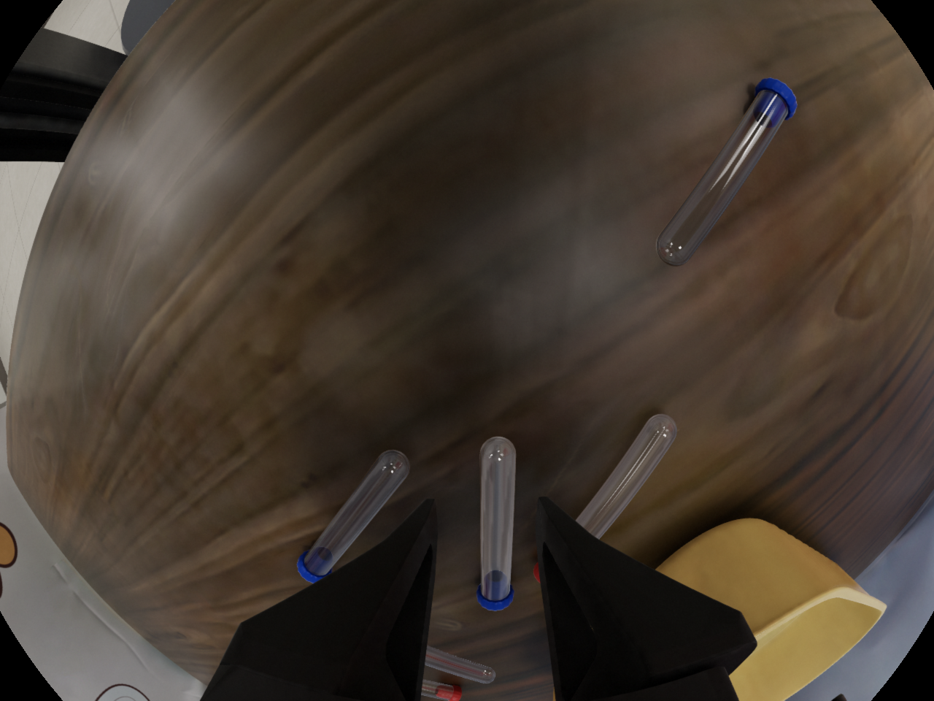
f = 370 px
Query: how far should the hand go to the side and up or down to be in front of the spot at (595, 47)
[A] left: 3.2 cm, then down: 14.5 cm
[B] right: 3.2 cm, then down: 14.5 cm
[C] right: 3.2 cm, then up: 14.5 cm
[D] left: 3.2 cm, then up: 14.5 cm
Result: C
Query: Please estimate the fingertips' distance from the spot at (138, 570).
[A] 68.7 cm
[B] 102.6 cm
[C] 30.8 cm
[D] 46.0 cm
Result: C
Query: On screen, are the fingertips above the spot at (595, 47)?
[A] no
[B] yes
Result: A
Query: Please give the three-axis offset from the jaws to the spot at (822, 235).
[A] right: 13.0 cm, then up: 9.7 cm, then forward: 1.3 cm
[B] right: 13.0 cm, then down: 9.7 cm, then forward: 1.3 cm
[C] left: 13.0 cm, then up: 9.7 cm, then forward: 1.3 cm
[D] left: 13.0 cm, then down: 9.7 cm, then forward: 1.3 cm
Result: A
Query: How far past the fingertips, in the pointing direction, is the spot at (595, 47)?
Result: 1.5 cm.
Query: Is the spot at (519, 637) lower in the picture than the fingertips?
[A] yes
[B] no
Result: A
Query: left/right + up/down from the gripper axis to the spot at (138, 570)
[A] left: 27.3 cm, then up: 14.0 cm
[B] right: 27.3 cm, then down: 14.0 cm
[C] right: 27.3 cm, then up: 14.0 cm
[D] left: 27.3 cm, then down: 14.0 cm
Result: D
